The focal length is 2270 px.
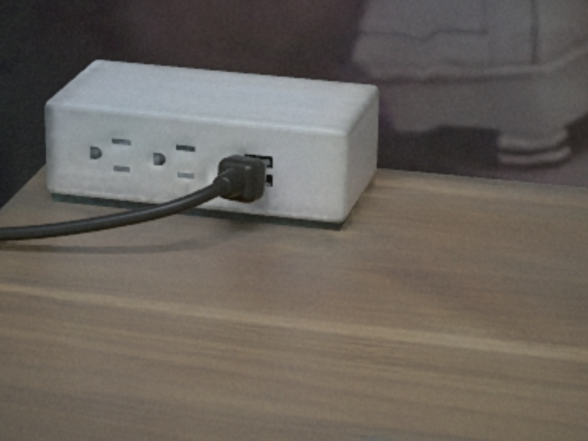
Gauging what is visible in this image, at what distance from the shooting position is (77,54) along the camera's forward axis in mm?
1113

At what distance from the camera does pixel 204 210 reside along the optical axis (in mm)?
1026

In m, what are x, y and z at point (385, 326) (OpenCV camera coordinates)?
(0.037, 0.043, 0.921)

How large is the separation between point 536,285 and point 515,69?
0.439 ft

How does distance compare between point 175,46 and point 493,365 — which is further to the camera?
point 175,46

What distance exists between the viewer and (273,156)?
1006mm

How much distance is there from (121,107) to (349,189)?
10.9 centimetres

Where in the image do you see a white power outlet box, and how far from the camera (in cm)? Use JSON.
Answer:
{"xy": [193, 118], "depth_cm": 101.0}

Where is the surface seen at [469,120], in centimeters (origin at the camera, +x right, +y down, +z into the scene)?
(8.2, -4.7, 106.6)

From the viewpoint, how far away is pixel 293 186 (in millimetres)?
1009

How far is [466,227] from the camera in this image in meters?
1.019

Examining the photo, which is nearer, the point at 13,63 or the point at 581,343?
the point at 581,343

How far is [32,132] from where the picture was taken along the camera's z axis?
112.9 cm

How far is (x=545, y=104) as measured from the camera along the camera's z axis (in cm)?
105.6

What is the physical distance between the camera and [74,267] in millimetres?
974

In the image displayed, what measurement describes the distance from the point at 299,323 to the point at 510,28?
20.4 centimetres

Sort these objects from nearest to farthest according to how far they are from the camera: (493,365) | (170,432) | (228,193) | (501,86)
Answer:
(170,432) < (493,365) < (228,193) < (501,86)

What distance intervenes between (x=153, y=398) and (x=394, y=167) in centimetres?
26.3
